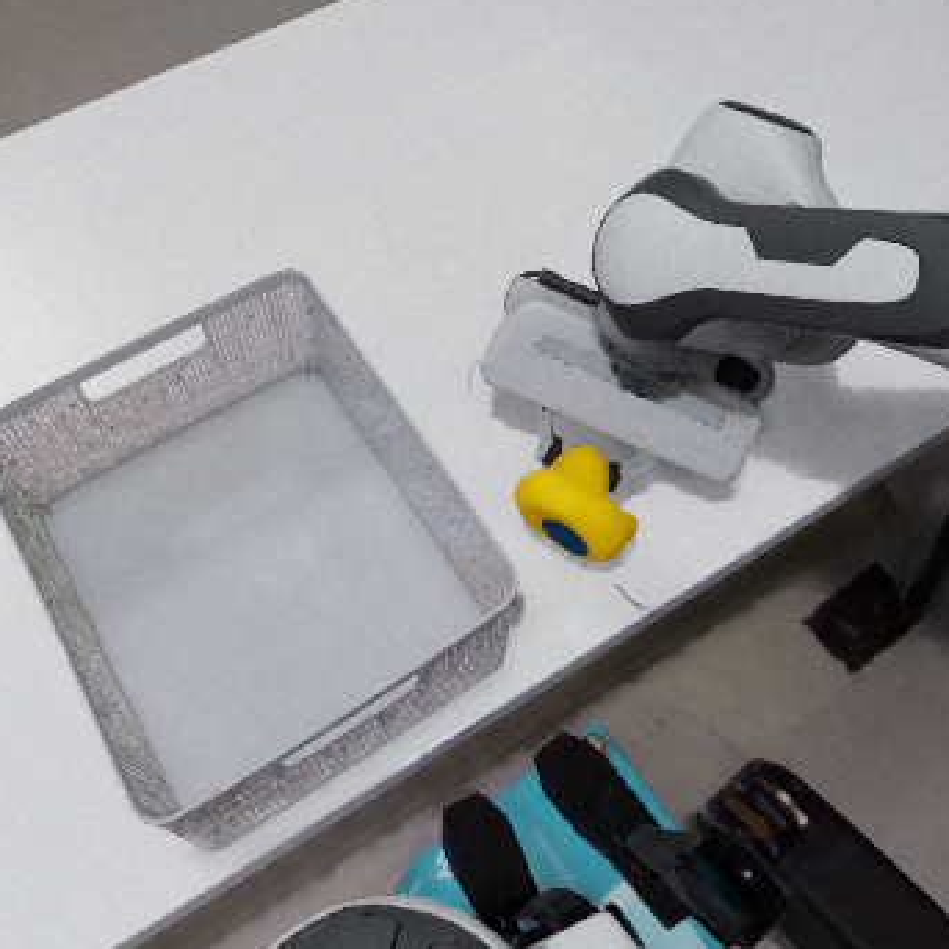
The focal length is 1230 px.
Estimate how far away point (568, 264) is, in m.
1.12
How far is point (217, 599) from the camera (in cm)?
93.3
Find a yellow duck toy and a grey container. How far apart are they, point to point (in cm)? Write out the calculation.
Yellow duck toy: at (582, 499), depth ≈ 85.7 cm
Grey container: at (178, 543), depth ≈ 96.2 cm
Gap across the image ≈ 31.2 cm
Depth gap = 96.2 − 85.7 = 10.5 cm
Total distance = √(gap across the image² + depth gap²) = √(31.2² + 10.5²) = 32.9 cm
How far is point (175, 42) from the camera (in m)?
2.50
